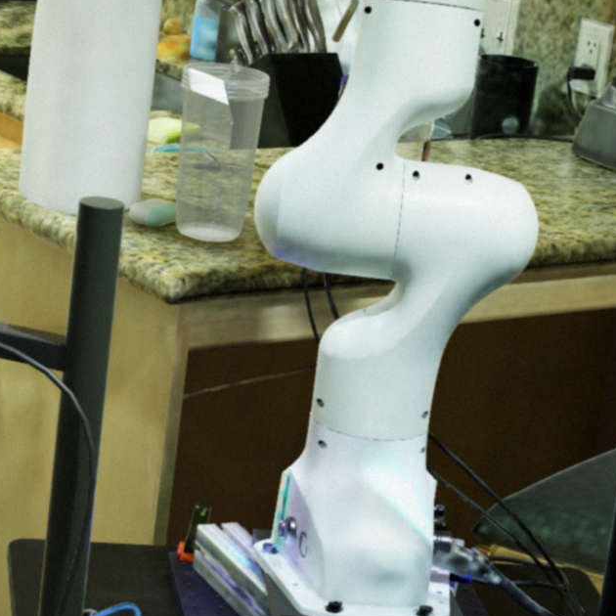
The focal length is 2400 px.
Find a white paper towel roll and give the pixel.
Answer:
(69, 124)

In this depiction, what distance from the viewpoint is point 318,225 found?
6.972 feet

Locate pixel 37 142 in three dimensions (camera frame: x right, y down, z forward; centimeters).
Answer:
(-31.4, -19.2, 279.0)

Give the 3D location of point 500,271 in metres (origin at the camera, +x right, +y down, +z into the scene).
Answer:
(0.172, -0.033, 2.148)

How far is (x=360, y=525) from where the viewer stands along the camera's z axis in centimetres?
214.7

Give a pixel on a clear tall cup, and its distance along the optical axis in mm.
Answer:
[215, 96], 2653 mm

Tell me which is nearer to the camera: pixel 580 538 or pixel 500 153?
pixel 580 538

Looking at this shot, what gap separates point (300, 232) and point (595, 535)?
0.98 meters

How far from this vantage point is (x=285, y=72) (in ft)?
10.98

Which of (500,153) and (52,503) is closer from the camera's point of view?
(52,503)

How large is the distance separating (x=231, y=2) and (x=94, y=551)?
2057 mm

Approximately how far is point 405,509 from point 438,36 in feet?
1.39

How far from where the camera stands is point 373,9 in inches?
83.91

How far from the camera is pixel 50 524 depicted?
1710 millimetres

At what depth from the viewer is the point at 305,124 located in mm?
3339

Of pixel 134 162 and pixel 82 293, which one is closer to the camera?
pixel 82 293

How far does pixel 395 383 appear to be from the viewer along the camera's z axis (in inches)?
85.29

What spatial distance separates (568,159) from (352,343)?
1.30m

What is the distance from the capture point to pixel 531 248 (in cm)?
215.8
